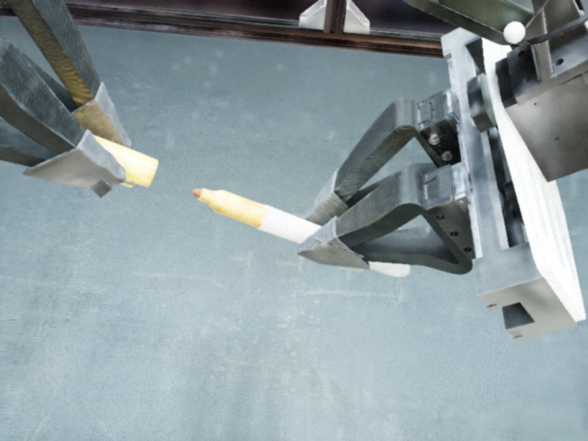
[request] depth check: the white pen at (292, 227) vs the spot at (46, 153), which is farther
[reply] white pen at (292, 227)
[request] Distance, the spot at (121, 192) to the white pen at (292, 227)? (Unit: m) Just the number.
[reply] 0.297
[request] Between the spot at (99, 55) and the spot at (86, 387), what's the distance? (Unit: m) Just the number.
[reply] 0.390
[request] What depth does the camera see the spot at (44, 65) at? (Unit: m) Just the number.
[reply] 0.674
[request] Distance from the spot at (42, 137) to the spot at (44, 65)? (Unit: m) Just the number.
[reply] 0.491
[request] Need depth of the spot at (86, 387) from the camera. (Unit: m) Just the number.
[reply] 0.442
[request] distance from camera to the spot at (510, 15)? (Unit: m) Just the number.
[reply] 0.178
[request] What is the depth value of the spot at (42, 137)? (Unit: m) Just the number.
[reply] 0.234
